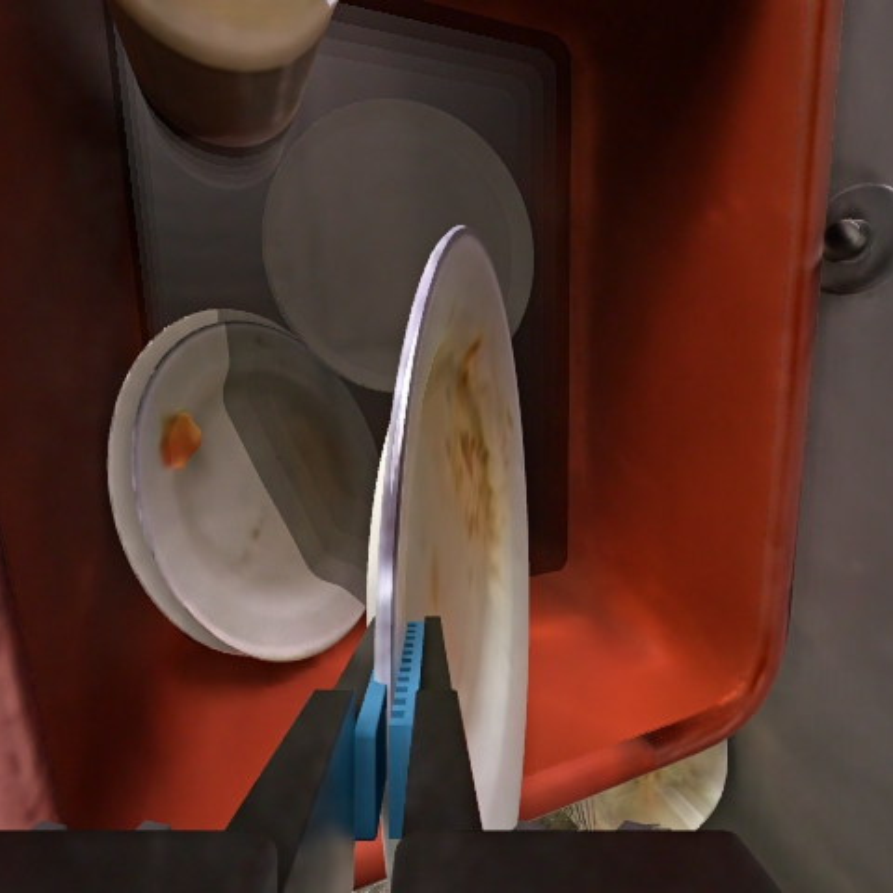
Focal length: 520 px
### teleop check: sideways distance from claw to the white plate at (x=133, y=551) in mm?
Left: 157 mm

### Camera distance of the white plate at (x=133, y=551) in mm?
281 mm

